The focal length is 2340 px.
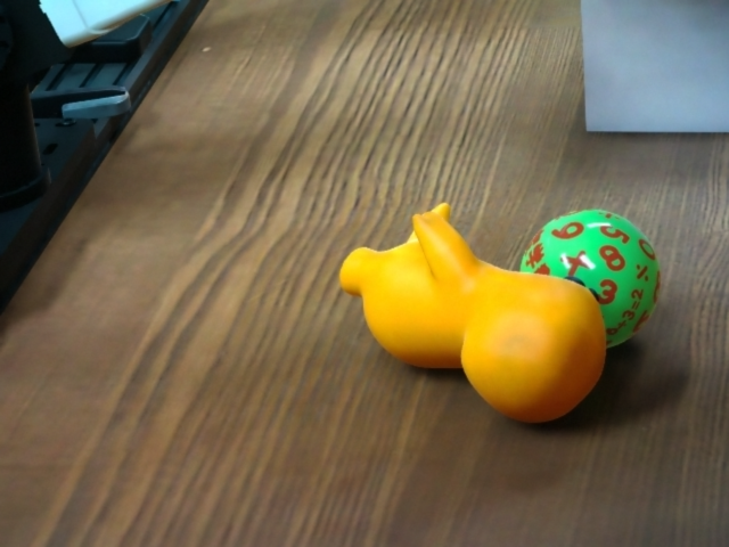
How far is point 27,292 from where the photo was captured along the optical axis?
122.0 centimetres

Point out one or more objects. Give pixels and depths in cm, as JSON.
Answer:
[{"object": "orange yellow dinosaur toy", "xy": [490, 327], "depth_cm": 102.7}]

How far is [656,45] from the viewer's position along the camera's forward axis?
51.87 inches

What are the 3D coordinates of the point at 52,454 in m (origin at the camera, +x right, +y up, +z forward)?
(-0.142, -0.082, 1.064)

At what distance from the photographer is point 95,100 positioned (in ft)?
4.575

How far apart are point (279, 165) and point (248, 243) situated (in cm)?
10.3

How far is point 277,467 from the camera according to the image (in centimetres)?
103.6

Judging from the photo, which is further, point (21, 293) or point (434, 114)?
point (434, 114)

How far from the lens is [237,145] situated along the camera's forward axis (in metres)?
1.377

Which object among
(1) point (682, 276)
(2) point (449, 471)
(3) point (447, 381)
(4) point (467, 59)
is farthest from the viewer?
(4) point (467, 59)

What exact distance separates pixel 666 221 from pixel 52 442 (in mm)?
358

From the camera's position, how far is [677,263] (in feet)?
3.894

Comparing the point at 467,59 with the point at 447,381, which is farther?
the point at 467,59

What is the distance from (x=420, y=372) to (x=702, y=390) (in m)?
0.133

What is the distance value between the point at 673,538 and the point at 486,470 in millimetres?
98

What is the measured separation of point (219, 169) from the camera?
1.347m

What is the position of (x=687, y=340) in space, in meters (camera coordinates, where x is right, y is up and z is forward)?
(0.154, -0.032, 1.112)

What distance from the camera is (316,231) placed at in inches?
49.52
